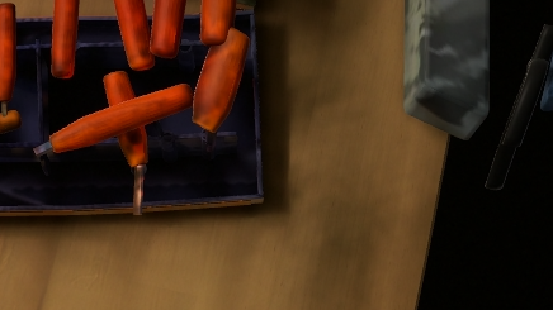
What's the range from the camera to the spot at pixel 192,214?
177 cm
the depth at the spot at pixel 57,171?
177 cm
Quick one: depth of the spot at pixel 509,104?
274 cm
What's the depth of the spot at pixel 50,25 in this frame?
178 cm
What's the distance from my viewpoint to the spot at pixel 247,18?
178 cm
